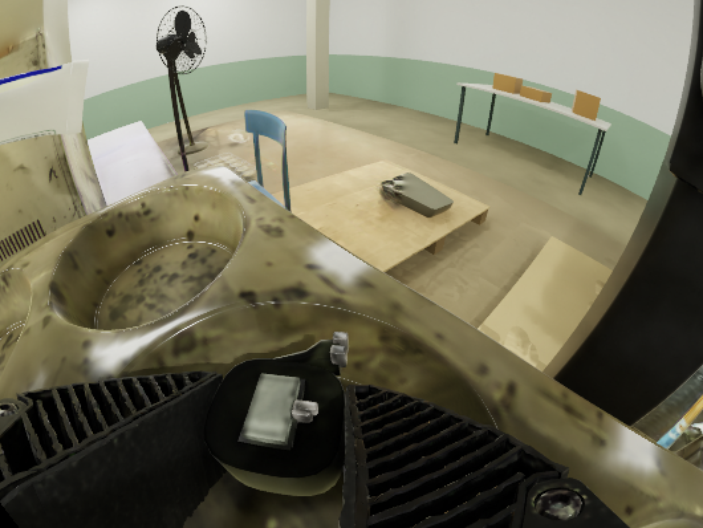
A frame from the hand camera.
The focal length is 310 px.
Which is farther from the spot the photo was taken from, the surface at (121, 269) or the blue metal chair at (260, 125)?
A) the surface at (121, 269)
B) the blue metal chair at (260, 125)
B
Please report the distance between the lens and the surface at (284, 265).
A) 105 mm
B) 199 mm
A
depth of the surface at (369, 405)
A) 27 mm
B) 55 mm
B
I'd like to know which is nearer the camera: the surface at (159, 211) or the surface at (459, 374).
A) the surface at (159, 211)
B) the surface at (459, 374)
B
